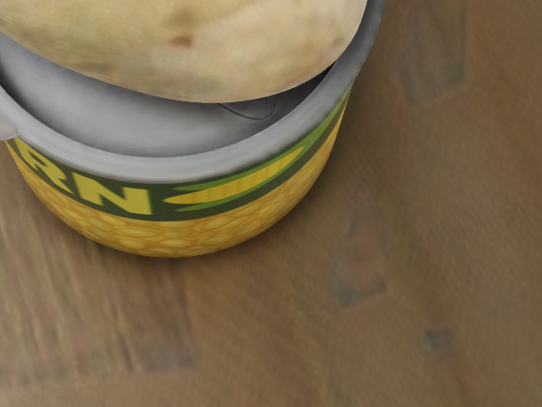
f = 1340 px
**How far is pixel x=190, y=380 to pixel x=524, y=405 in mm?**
59

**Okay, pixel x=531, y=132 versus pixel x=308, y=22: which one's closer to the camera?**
pixel x=308, y=22

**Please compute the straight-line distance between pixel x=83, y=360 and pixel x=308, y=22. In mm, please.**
90

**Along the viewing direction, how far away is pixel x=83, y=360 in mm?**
239

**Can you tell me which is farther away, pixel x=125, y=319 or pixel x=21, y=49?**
pixel x=125, y=319

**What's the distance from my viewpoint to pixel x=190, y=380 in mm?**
239

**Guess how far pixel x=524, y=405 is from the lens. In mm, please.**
241

